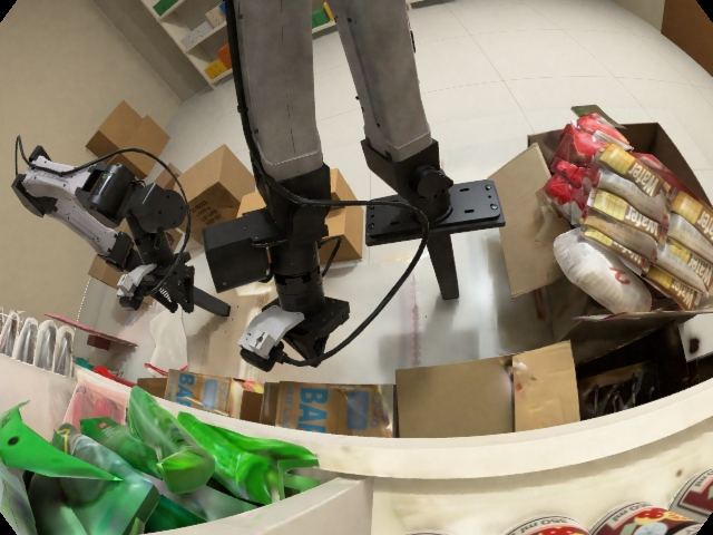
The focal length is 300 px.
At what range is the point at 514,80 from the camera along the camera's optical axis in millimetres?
979

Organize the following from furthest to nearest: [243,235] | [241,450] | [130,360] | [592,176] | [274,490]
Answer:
[130,360] → [592,176] → [243,235] → [241,450] → [274,490]

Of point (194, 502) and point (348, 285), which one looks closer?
point (194, 502)

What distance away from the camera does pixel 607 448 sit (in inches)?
4.08

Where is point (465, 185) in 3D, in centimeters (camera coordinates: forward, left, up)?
(41.7, -16.3, 12.3)

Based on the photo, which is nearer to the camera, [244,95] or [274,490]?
[274,490]

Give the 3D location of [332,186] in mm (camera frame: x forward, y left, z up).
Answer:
(736, 61, 205)

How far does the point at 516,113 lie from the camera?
89.7cm

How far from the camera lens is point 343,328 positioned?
2.572 ft

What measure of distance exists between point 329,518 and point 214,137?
6.944 feet

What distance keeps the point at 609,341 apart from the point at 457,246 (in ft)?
1.559

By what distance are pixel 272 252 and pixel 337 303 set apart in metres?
0.106

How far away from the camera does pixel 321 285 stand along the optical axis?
0.352 m

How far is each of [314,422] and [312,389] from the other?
52mm

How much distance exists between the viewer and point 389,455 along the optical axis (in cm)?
15.2

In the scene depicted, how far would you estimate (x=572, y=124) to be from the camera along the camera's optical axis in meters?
0.440

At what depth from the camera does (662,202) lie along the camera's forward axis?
0.232 m
